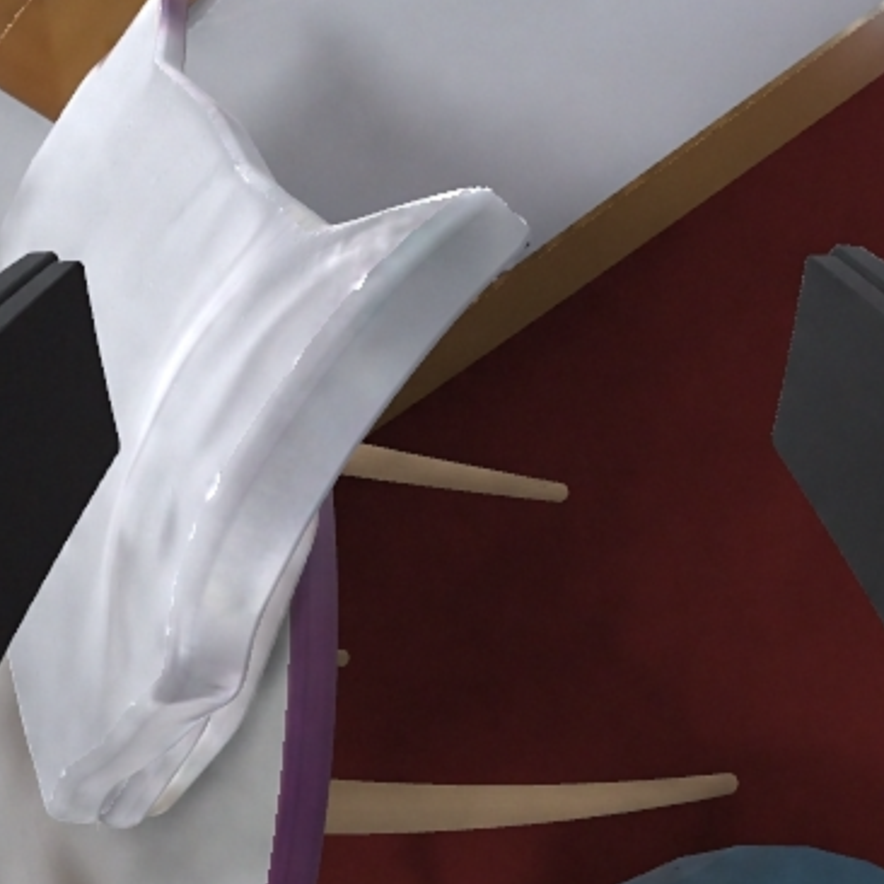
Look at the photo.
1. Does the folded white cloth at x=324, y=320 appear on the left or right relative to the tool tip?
left
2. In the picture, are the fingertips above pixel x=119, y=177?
no
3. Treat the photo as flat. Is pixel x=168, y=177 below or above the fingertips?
above
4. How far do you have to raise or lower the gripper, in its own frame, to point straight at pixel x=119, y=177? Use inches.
2.2 inches down
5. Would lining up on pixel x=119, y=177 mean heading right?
no
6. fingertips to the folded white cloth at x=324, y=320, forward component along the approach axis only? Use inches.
around 3.7 inches
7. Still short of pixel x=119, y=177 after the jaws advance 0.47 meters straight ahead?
no
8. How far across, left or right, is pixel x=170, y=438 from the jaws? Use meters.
0.072 meters to the left
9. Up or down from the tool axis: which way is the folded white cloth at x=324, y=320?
down
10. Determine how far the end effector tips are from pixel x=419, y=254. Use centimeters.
around 10.7 centimeters
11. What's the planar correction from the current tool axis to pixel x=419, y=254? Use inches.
0.2 inches to the left, 1.0 inches down
